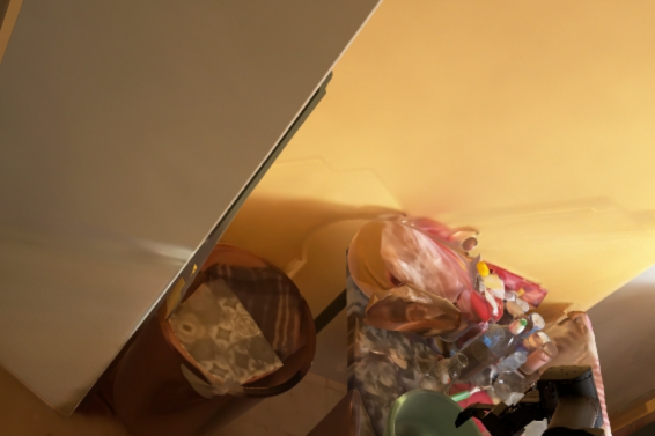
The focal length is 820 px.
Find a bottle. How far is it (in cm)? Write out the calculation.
Position in the image: (486, 344)
Opposite edges: (473, 340), (491, 364)
Apparent size = √((491 - 473)² + (364 - 340)²) = 30 px
Physical size ≈ 7.6 cm
Depth = focal length · physical size / apparent size = 820 · 7.6 / 30 = 207.7 cm
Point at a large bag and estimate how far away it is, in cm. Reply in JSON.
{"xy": [370, 249], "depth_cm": 215.6}
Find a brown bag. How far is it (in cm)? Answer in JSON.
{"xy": [388, 305], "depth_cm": 216.7}
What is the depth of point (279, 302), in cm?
235.5
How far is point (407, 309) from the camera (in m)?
2.20
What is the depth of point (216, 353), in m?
2.14
